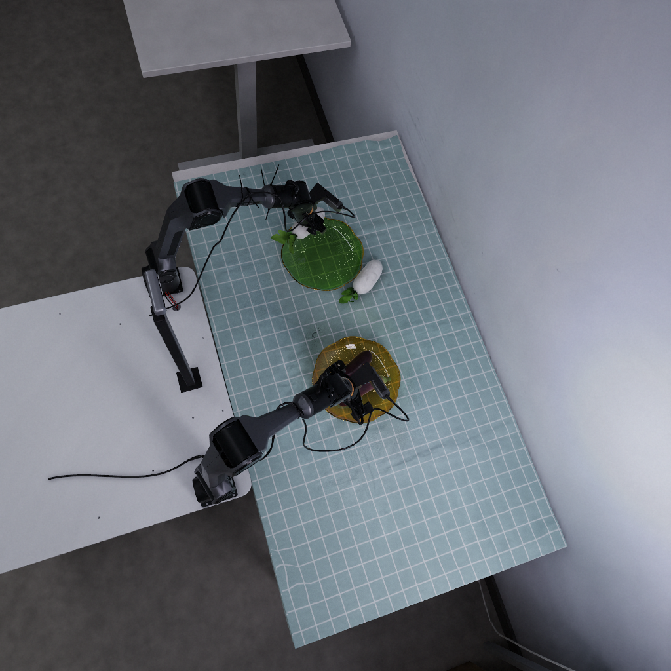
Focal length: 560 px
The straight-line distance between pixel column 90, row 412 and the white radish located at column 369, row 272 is 0.86 meters.
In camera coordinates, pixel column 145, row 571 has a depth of 2.06 meters.
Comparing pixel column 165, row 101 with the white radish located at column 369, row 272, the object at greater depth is pixel column 165, row 101.
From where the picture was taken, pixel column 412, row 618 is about 2.12 meters away.
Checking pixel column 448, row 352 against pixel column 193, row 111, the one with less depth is pixel column 448, row 352.
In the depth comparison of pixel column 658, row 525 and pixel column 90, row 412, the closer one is pixel column 658, row 525.
